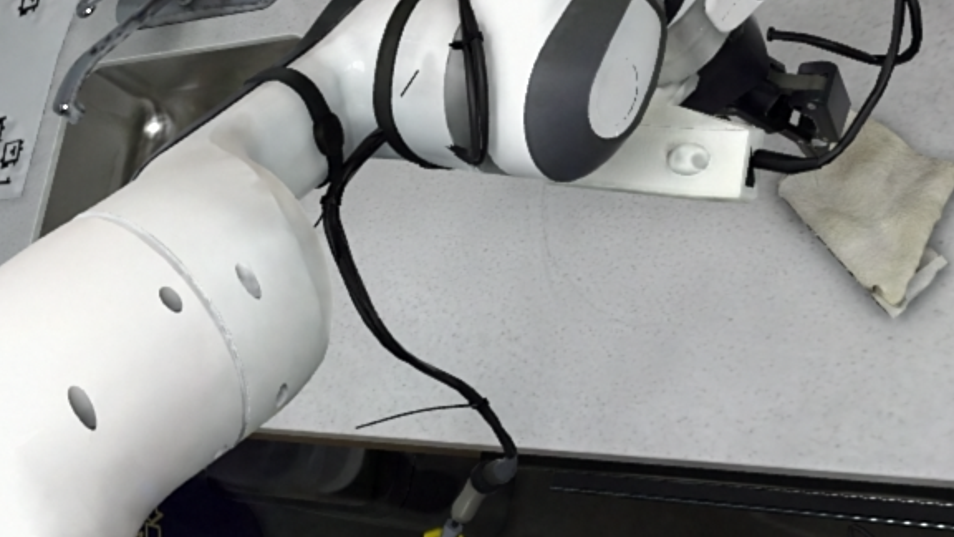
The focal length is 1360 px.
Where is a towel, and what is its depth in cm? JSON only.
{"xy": [867, 209], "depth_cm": 98.3}
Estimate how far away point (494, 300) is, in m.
1.176
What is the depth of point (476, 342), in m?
1.176
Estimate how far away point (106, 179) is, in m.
1.673
